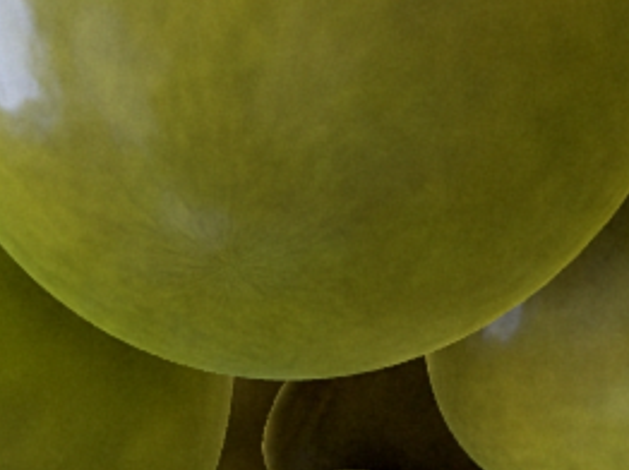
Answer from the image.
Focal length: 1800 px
(1) Work out how far point (157, 85) is from the camera's viewpoint.
(1) 1.4 cm
(2) 2.6 cm
(3) 9.3 cm
(4) 4.9 cm
Solution: 3
(2) Which one is less deep in the scene, point (51, 25) or point (589, 279)?
(1) point (51, 25)
(2) point (589, 279)
Solution: 1
(3) Taking 20 cm as the threshold, is point (584, 171) beyond it from the camera?
(1) Yes
(2) No
Solution: 2
(4) Find the depth of point (356, 137).
(1) 2.9 cm
(2) 16.7 cm
(3) 5.2 cm
(4) 9.3 cm
Solution: 4
(5) Check: point (130, 255) nearer than 22 cm to camera?
(1) No
(2) Yes
Solution: 2
(6) I want to know how far point (399, 123) is from the camera.
(1) 9.4 cm
(2) 15.0 cm
Solution: 1
